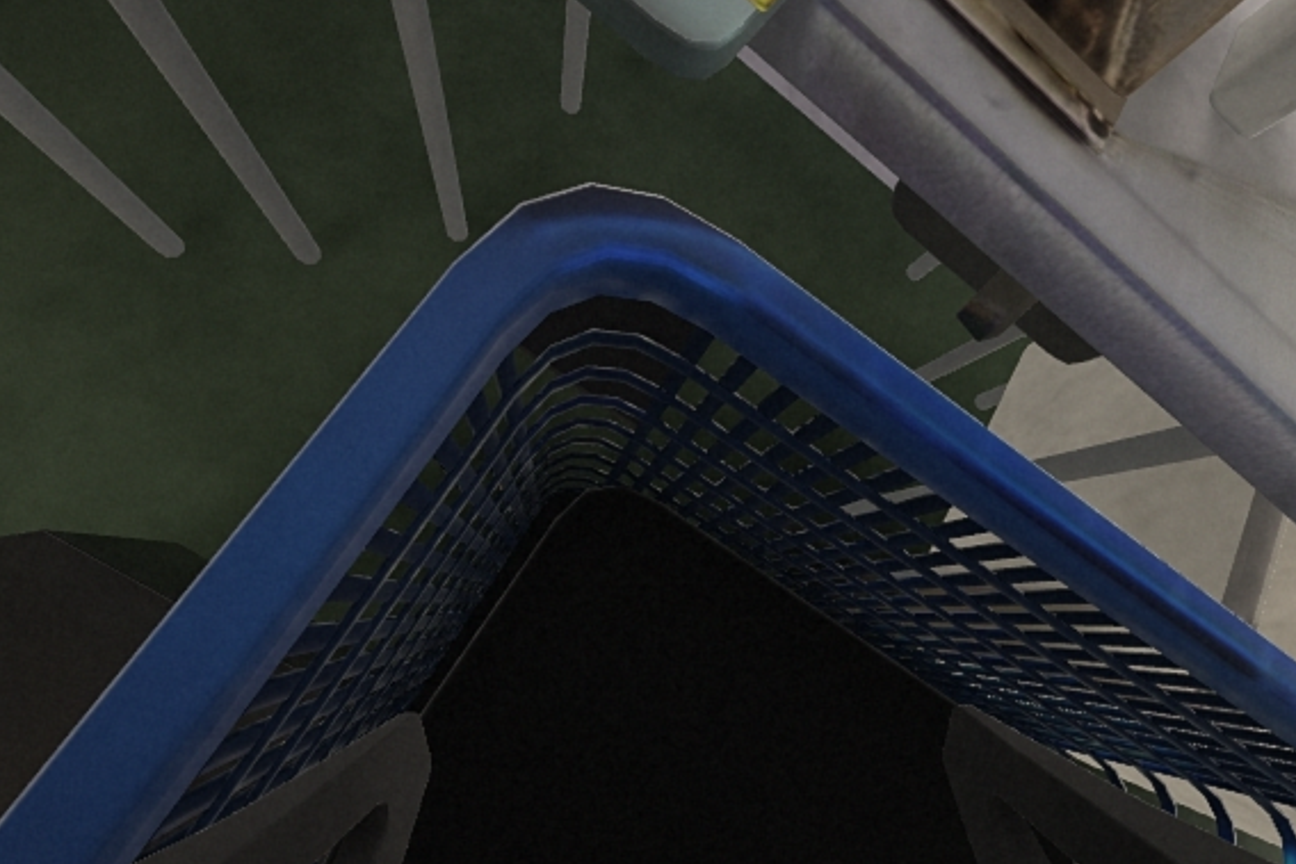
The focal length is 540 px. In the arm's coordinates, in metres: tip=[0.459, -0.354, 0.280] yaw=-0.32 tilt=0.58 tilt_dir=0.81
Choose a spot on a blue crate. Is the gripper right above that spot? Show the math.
Blue crate: at (138, 732)
Where the gripper would land: (576, 622)
Offset right in the picture ≈ -0.121 m
Offset up in the picture ≈ -0.006 m
Picture right, in the arm's axes = (cos(yaw), sin(yaw)) = (cos(-0.32), sin(-0.32)) = (0.949, -0.315)
Picture up, in the arm's axes = (-sin(yaw), cos(yaw)) = (0.315, 0.949)
Move = offset right * picture right + offset up * picture up = -0.121 * (0.949, -0.315) + (-0.006) * (0.315, 0.949) = (-0.117, 0.032) m
Target = tip + move = (0.459, -0.354) + (-0.117, 0.032) = (0.342, -0.322) m
Distance to move = sqrt((-0.117)^2 + 0.032^2) = 0.121 m
Lined up (within 0.02 m)? 0.121 >= 0.02, so no
